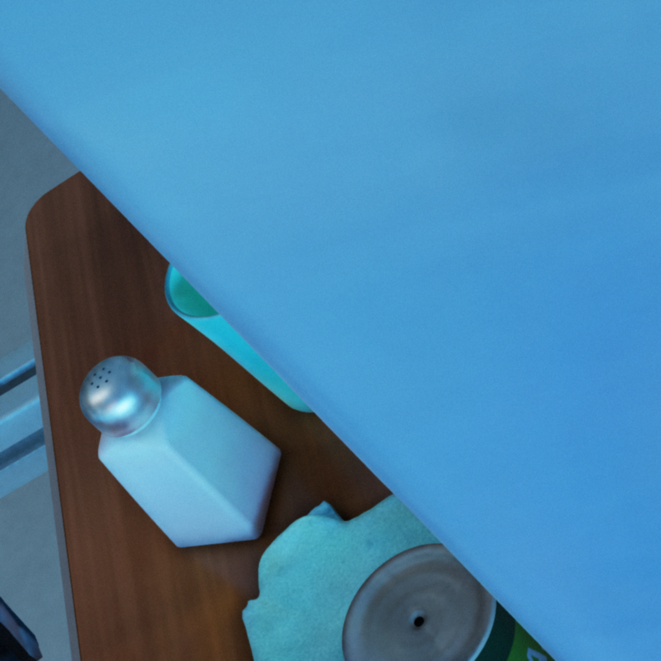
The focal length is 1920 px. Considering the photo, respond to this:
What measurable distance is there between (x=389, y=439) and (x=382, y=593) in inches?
6.20

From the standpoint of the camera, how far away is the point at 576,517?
38.6 cm

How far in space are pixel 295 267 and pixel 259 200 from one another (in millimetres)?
17

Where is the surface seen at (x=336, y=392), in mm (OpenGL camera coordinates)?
(1, -11, -347)

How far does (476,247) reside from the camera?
33.0cm

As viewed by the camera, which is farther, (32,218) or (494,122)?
(32,218)

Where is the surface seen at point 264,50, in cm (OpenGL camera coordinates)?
(-1.0, 4.3, -29.2)

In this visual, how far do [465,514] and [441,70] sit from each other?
0.109 meters

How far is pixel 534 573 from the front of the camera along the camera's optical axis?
39.6cm

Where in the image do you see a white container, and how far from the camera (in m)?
(193,434), 0.620 m

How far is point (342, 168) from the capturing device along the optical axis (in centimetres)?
31.2

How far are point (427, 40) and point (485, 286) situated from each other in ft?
0.182

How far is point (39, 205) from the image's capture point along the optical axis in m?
0.821

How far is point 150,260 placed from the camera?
29.87 inches

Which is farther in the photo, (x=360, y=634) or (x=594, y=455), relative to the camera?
(x=360, y=634)

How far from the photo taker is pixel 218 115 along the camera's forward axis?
0.299m

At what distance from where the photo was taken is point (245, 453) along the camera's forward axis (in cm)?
64.0
